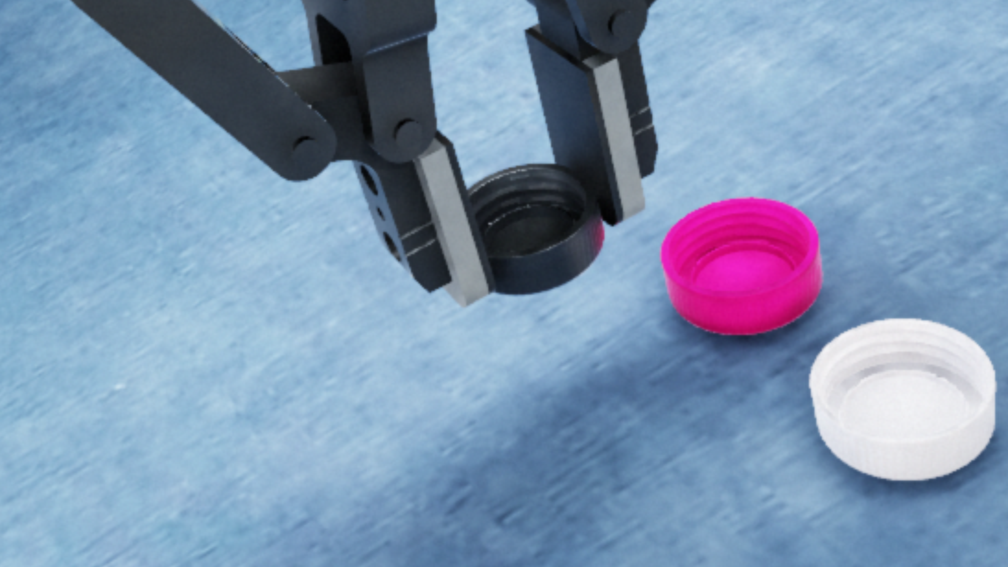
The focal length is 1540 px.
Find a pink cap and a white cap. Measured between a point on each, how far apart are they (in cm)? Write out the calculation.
Pink cap: pixel (745, 280), depth ≈ 33.5 cm
White cap: pixel (890, 389), depth ≈ 29.9 cm
Offset in the image plane ≈ 2.6 cm
Depth offset = 33.5 - 29.9 = 3.6 cm
Total distance = sqrt(offset in the image plane^2 + depth offset^2) = sqrt(2.6^2 + 3.6^2) = 4.4 cm
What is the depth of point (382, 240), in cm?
29.3
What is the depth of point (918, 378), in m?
0.30
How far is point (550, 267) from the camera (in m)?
0.29
